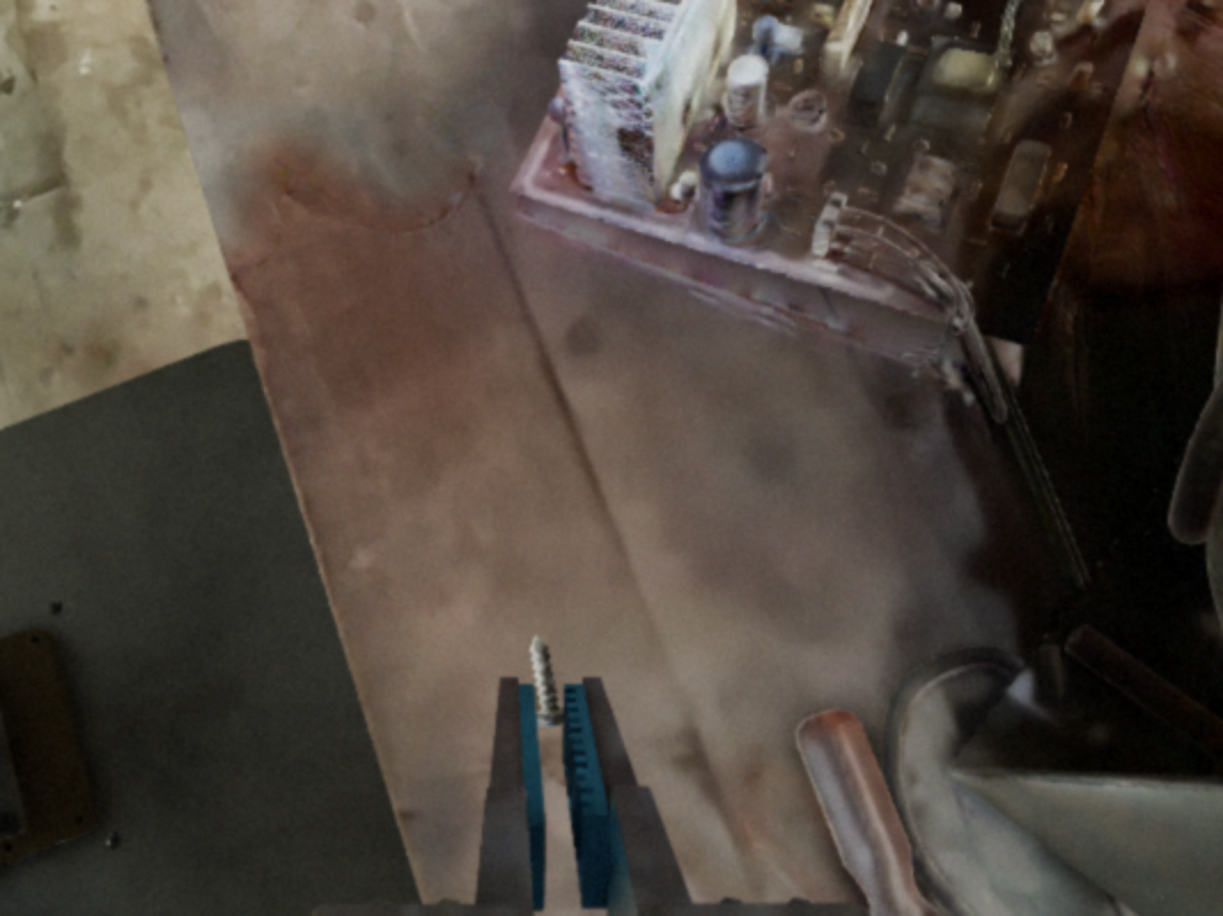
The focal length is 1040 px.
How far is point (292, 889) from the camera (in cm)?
79.6
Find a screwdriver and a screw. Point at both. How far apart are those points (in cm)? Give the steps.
Screwdriver: at (882, 843), depth ≈ 32.7 cm
Screw: at (554, 719), depth ≈ 19.8 cm
Difference across the image ≈ 13.2 cm
Depth difference = 32.7 - 19.8 = 12.9 cm
Straight-line distance = √(difference across the image² + depth difference²) = √(13.2² + 12.9²) = 18.5 cm
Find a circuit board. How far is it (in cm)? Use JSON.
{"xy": [896, 184], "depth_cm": 36.9}
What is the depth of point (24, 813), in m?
0.786
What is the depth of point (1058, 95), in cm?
37.0
